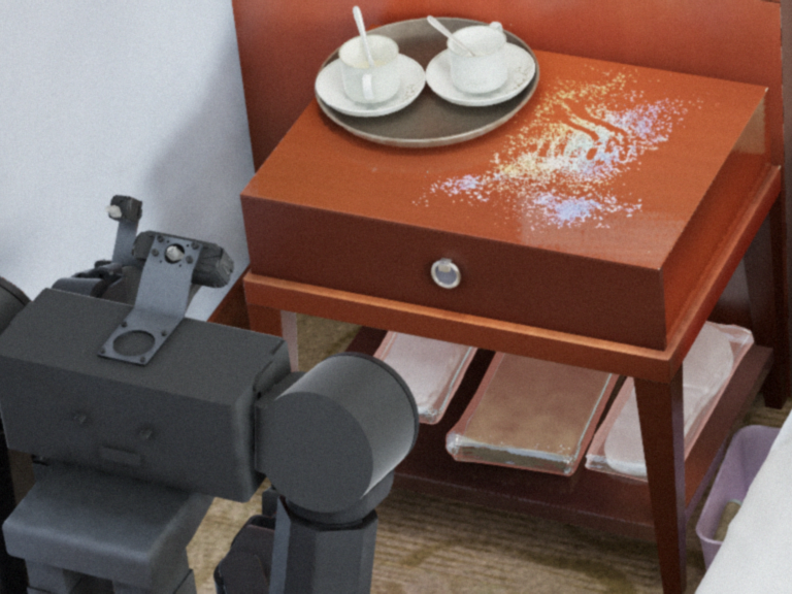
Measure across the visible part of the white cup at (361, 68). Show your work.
Actual size ≈ 6.9 cm
Opposite edges: (342, 70), (398, 67)
Apparent size = √((398 − 342)² + (70 − 67)²) = 56 px
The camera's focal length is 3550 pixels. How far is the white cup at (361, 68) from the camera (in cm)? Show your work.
Depth = focal length × actual size ÷ apparent size = 3550 × 6.9 ÷ 56 = 437.4 cm
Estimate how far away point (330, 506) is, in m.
3.26
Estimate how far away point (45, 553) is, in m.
3.30
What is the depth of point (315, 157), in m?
4.26
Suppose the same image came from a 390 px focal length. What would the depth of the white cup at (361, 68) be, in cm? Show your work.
Depth = focal length × actual size ÷ apparent size = 390 × 6.9 ÷ 56 = 48.1 cm
